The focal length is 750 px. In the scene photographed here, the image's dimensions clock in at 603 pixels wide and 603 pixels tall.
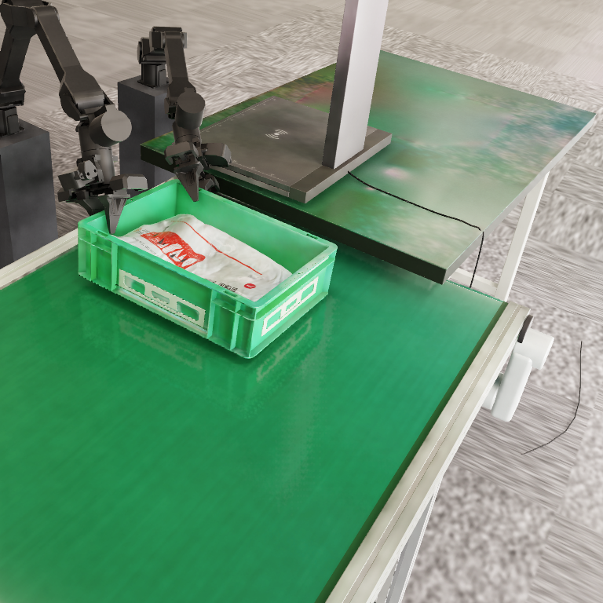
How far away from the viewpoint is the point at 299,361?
1331 millimetres

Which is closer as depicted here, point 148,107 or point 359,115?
point 359,115

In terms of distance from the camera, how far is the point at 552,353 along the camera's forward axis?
2653 mm

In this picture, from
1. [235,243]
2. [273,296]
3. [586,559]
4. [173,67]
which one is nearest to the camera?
[273,296]

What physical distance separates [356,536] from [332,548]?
0.131 ft

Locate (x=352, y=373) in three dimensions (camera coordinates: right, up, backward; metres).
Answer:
(0.089, -0.126, -1.322)

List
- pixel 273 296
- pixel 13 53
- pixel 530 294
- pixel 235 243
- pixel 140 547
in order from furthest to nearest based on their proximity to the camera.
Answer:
pixel 530 294
pixel 13 53
pixel 235 243
pixel 273 296
pixel 140 547

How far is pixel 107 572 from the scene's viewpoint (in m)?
0.943

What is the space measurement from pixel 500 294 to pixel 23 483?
1.931m

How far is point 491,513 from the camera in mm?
2039

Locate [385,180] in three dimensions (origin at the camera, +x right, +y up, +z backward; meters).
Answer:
(0.197, 0.284, -1.773)

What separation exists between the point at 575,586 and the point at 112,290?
1.358m

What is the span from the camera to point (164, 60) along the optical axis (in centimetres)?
202.2

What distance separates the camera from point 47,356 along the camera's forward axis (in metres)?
1.263

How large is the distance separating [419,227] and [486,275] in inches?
59.11

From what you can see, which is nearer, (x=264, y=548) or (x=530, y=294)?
(x=264, y=548)

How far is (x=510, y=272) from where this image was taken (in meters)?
2.562

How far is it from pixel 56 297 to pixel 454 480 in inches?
49.32

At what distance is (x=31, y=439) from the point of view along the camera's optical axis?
3.635 ft

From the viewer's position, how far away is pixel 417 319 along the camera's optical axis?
148.4 centimetres

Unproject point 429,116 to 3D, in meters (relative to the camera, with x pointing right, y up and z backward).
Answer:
(0.365, 0.528, -2.152)

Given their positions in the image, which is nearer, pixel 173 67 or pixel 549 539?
pixel 173 67

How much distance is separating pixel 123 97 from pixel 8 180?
0.504 m
